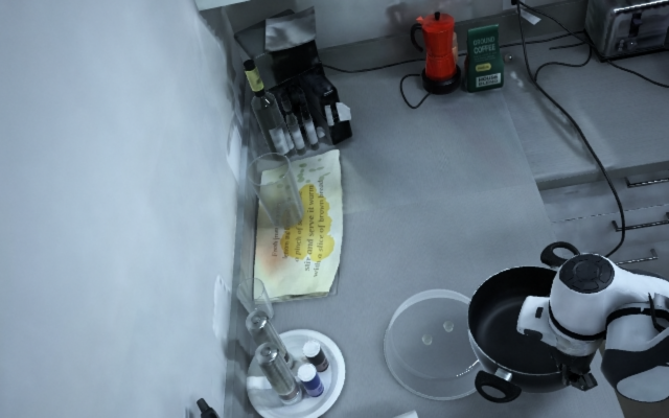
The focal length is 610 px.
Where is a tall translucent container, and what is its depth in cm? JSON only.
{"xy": [278, 184], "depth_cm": 150.9}
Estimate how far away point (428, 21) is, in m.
1.78
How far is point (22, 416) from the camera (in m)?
0.65
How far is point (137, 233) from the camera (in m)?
1.00
